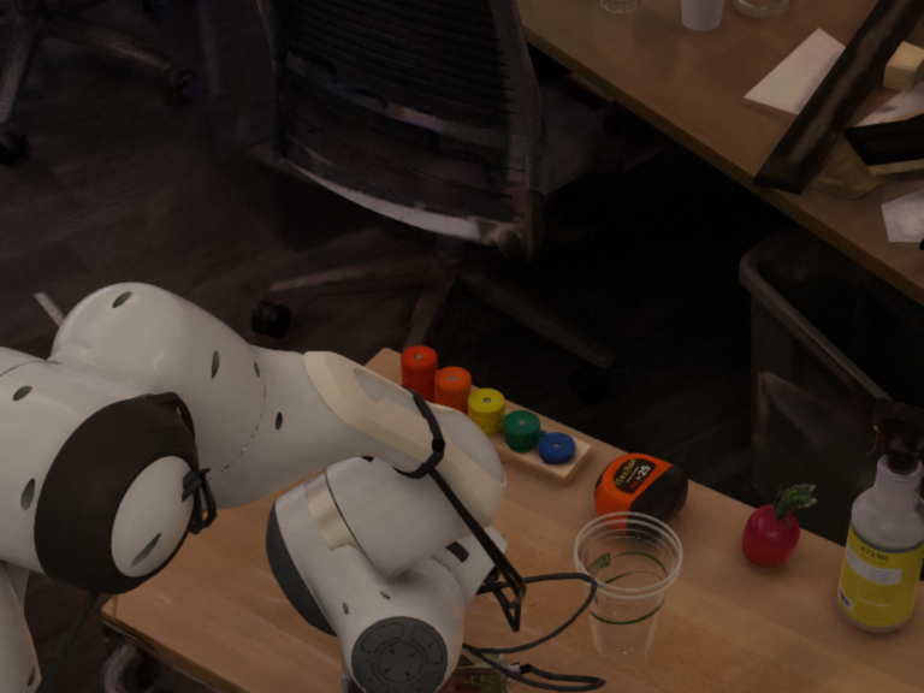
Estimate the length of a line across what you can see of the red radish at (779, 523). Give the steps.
Actual size ≈ 4.5 cm
Opposite edges: (754, 512), (799, 532)
Size in pixels = √((799 − 754)² + (532 − 512)²) = 49 px
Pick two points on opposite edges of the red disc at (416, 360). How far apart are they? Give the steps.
Actual size ≈ 3.6 cm
Opposite edges: (400, 360), (436, 360)
Size in pixels = 436 − 400 = 36 px
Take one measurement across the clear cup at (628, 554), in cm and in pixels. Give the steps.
Actual size ≈ 9.3 cm
Opposite edges: (575, 554), (683, 554)
Size in pixels = 683 − 575 = 108 px
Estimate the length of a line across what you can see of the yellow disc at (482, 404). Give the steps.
Actual size ≈ 3.7 cm
Opposite edges: (468, 404), (505, 404)
Size in pixels = 505 − 468 = 37 px
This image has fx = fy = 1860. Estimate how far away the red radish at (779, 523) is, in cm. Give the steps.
Distance from the camera = focal length × actual size ÷ size in pixels = 1860 × 4.5 ÷ 49 = 170.8 cm
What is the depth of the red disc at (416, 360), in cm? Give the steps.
Distance from the camera = focal length × actual size ÷ size in pixels = 1860 × 3.6 ÷ 36 = 186.0 cm
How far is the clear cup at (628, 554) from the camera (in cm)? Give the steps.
Distance from the camera = focal length × actual size ÷ size in pixels = 1860 × 9.3 ÷ 108 = 160.2 cm
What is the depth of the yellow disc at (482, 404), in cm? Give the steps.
Distance from the camera = focal length × actual size ÷ size in pixels = 1860 × 3.7 ÷ 37 = 186.0 cm
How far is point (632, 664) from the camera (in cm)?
166.6
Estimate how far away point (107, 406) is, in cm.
99.1
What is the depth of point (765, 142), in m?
2.60
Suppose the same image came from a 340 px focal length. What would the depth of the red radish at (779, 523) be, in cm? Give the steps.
Distance from the camera = focal length × actual size ÷ size in pixels = 340 × 4.5 ÷ 49 = 31.2 cm
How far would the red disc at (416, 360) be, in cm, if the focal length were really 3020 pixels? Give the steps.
Distance from the camera = focal length × actual size ÷ size in pixels = 3020 × 3.6 ÷ 36 = 302.0 cm
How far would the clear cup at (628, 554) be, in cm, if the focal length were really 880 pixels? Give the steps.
Distance from the camera = focal length × actual size ÷ size in pixels = 880 × 9.3 ÷ 108 = 75.8 cm
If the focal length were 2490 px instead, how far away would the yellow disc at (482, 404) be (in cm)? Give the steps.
Distance from the camera = focal length × actual size ÷ size in pixels = 2490 × 3.7 ÷ 37 = 249.0 cm
